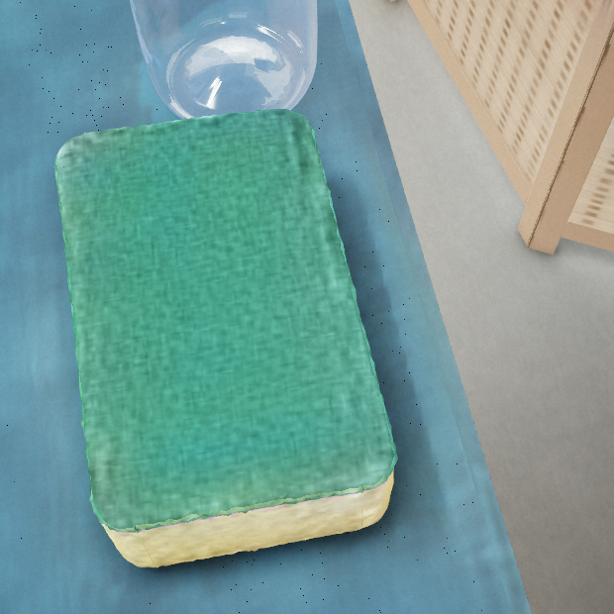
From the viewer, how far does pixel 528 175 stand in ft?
3.774

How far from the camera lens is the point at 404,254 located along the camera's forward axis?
26.2 centimetres

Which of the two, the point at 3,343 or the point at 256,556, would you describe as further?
the point at 3,343

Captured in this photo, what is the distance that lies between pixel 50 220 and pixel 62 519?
0.088 metres

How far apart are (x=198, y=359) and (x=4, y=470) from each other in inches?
2.39

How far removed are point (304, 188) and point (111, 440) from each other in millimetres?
79

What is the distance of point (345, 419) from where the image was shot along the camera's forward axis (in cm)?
20.7

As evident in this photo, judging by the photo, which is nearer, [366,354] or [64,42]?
[366,354]

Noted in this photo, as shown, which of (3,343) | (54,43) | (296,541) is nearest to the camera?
(296,541)

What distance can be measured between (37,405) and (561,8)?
84.9 centimetres

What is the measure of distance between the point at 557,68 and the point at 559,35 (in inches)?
1.50

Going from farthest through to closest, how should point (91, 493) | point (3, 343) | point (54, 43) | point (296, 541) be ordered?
1. point (54, 43)
2. point (3, 343)
3. point (296, 541)
4. point (91, 493)

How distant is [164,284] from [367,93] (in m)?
0.103

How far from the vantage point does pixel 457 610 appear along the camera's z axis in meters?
0.215

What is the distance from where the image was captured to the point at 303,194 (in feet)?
0.779

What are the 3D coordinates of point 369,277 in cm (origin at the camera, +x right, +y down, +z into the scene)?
(1.7, -0.8, 25.9)

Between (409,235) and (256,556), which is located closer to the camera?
(256,556)

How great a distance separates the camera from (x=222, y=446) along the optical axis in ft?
0.672

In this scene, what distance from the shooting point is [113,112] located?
0.291 meters

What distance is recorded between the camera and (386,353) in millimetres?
247

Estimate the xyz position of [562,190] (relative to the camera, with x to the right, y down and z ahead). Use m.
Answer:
(0.293, -0.133, 1.087)

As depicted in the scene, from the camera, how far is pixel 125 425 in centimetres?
20.8

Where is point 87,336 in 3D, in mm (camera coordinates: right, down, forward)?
(-51, 7, 220)
